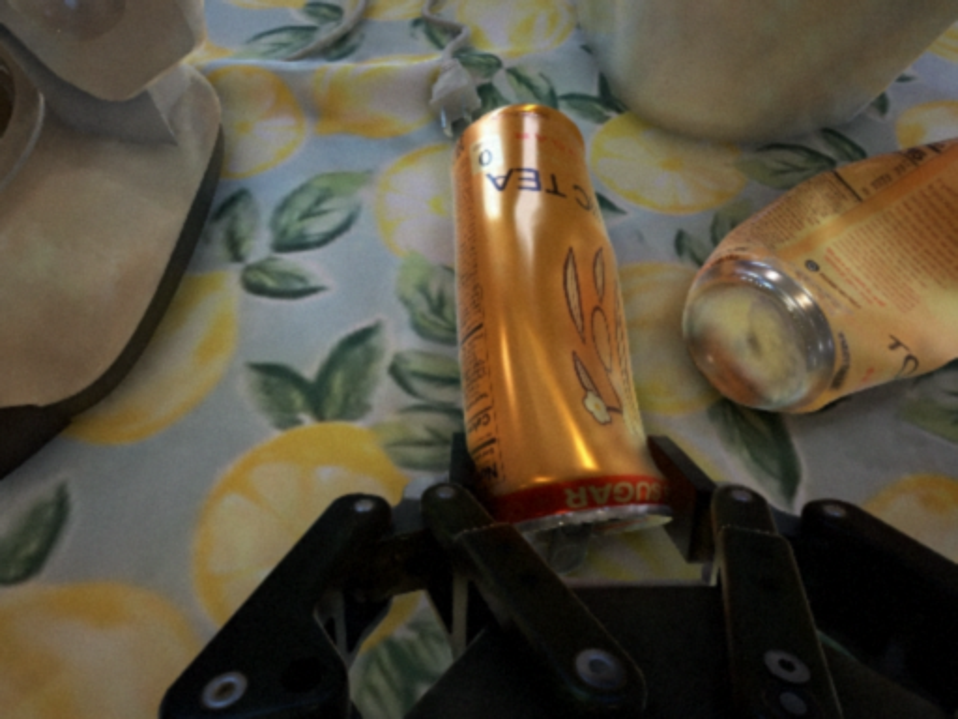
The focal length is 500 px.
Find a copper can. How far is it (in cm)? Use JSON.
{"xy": [584, 437], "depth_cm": 12.5}
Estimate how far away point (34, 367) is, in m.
0.161
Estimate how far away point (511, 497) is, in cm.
12.5
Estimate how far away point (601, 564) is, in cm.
16.3
